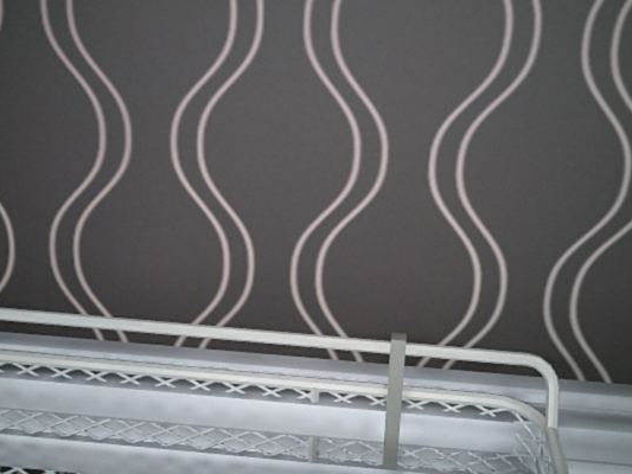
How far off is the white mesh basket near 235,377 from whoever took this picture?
Approx. 229 mm
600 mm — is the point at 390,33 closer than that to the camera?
Yes
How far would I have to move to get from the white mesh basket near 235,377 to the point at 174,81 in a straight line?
Approx. 95 mm
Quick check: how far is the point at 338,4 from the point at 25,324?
Approx. 153 mm
